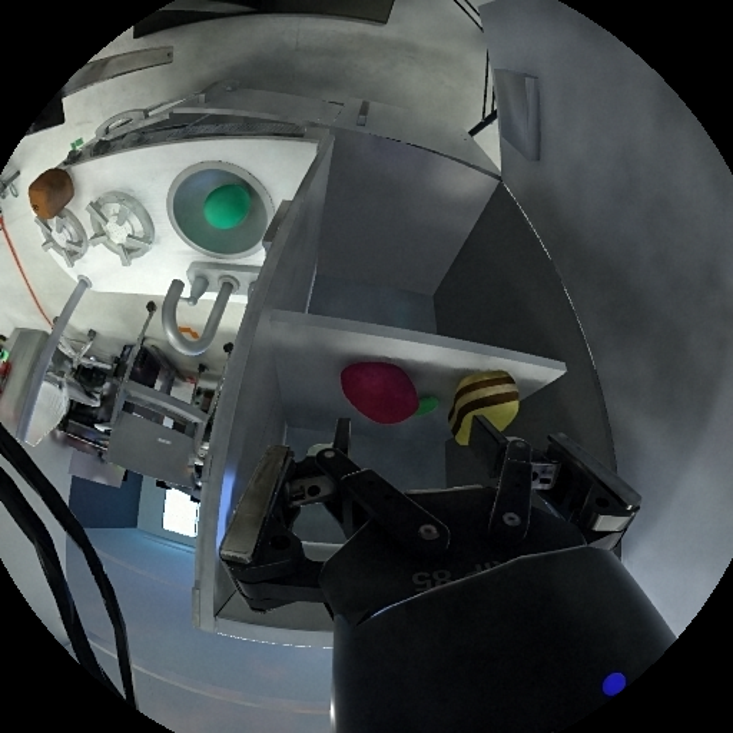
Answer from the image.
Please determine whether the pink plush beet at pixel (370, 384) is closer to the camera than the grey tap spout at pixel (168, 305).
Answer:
Yes.
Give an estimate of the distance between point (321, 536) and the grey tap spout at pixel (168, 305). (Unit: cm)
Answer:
About 34.7 cm.
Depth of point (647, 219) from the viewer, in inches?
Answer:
About 3.2 in.
